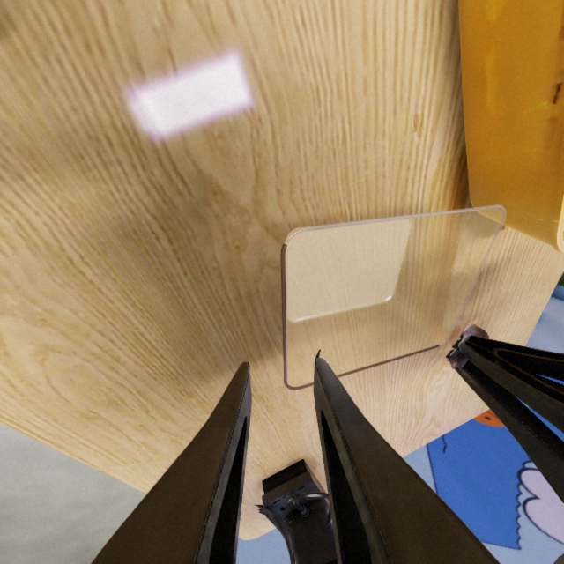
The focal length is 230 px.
What's the 3D distance the clear rectangular slab at (384, 274) to the surface at (15, 480)? Roughly is fine. Answer in a sentence. Answer: The estimated distance from the surface at (15, 480) to the clear rectangular slab at (384, 274) is 199 centimeters.
how far apart the surface at (532, 368) and the surface at (35, 486)
Roughly is fine. Answer in a sentence. Answer: The vector from the surface at (532, 368) to the surface at (35, 486) has a length of 207 centimeters.
Of the surface at (515, 352) and the clear rectangular slab at (384, 274), which has the smaller depth? Answer in a sentence. Answer: Between the surface at (515, 352) and the clear rectangular slab at (384, 274), the one closer to the camera is the surface at (515, 352).
Estimate the distance that separates the surface at (520, 106) and the surface at (515, 352). Roughly is fine. Answer in a sentence. Answer: A string stretched from the surface at (520, 106) to the surface at (515, 352) would measure 12 centimeters.
Looking at this photo, what's the depth of the surface at (15, 480)? Roughly is fine. Answer in a sentence. Answer: Relative to the camera, the surface at (15, 480) sits at a depth of 115 centimeters.
Is the separation between the surface at (532, 368) and the camera under 18 centimeters? Return a boolean. Answer: True
For this image, determine the depth of the surface at (520, 106). Roughly is fine. Answer in a sentence. Answer: The depth of the surface at (520, 106) is 11 centimeters.
